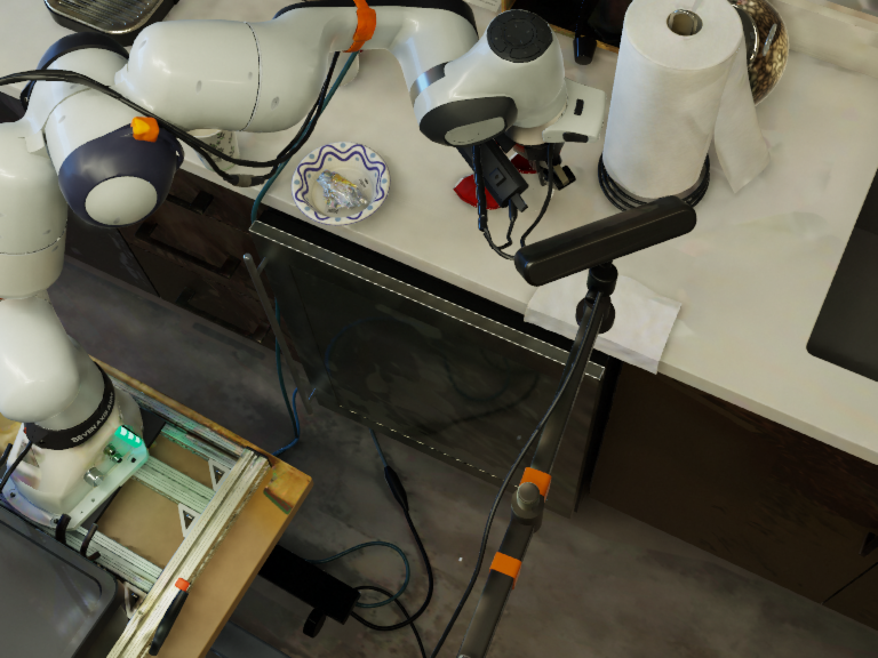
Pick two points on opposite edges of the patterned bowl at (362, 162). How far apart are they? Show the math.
Physical size ≈ 14.9 cm
Opposite edges: (291, 183), (389, 183)
Size in pixels = 389 − 291 = 98 px
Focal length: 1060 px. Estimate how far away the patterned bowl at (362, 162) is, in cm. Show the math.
Depth = focal length × physical size / size in pixels = 1060 × 14.9 / 98 = 161.2 cm
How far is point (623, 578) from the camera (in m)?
2.220
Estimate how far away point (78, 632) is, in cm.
128.4
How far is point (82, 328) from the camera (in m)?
2.541
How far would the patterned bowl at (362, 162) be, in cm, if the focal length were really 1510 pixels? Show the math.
Depth = focal length × physical size / size in pixels = 1510 × 14.9 / 98 = 229.6 cm
